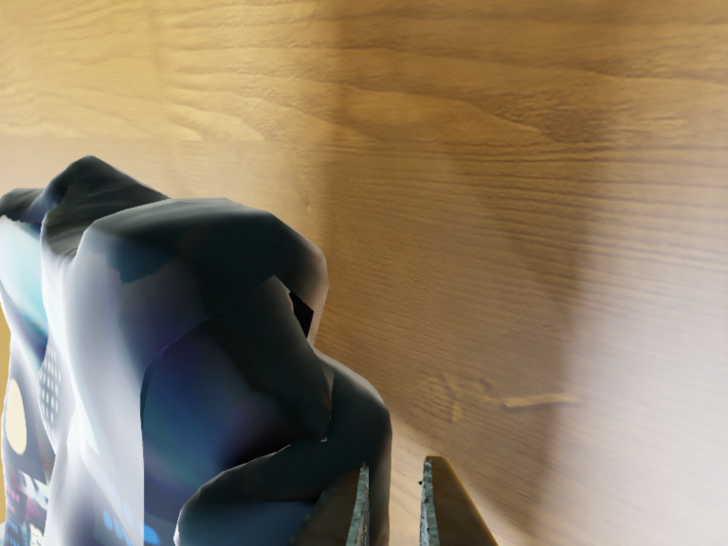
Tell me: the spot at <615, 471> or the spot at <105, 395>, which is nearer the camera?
spot at <105, 395>

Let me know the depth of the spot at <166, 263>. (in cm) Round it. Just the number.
10

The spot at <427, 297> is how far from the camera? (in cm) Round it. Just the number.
27

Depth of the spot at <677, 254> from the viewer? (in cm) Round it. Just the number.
19

